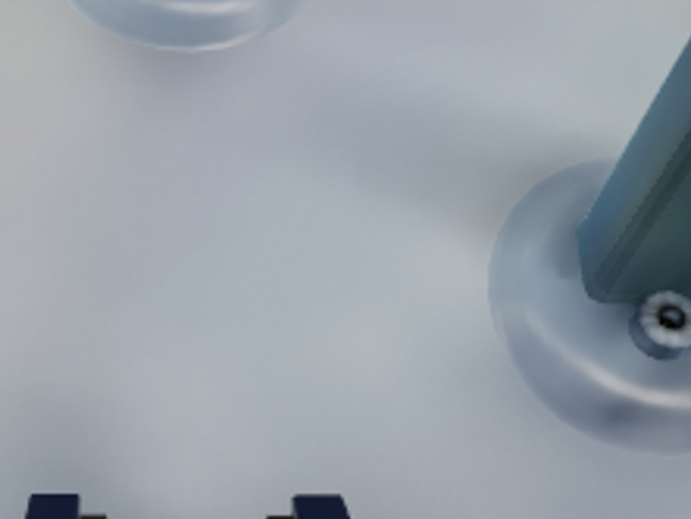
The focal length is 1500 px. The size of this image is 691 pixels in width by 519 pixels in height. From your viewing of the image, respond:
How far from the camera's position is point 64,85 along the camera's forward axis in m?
0.152

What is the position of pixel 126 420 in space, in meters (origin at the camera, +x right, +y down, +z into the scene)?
(-0.020, 0.015, 0.137)

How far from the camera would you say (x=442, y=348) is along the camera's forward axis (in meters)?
0.145

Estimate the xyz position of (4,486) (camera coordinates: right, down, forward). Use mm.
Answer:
(-30, 20, 133)

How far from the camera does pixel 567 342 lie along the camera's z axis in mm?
144

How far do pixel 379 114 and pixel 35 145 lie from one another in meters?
0.035

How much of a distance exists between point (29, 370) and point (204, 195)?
0.083ft

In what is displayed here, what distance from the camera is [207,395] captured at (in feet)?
0.457

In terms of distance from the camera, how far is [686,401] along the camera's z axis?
143 millimetres

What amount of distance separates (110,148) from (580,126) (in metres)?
0.048

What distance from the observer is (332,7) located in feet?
0.528

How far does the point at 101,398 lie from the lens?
0.138m

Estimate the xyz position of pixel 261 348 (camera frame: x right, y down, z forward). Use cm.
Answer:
(-0.8, 0.8, 14.2)

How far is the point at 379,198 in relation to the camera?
15.1 centimetres

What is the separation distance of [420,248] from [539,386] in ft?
0.057

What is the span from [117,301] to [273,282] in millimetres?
15

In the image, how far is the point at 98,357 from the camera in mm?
139
